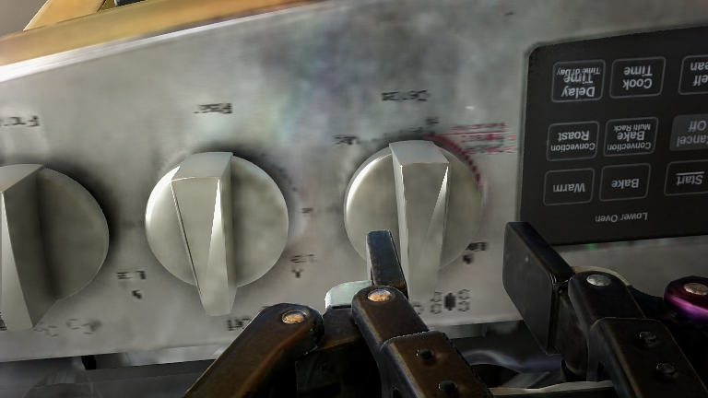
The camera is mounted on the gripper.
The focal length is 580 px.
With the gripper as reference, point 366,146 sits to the left.
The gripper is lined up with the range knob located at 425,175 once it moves 0 centimeters left and 2 centimeters up.
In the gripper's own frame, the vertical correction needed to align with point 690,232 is 2 centimeters down.
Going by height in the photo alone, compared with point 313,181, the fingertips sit lower.
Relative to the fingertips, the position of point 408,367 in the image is lower.
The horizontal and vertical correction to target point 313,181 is 4 centimeters left and 1 centimeter up.
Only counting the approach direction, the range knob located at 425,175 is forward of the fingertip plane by 2 centimeters.
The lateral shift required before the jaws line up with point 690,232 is 12 centimeters right.
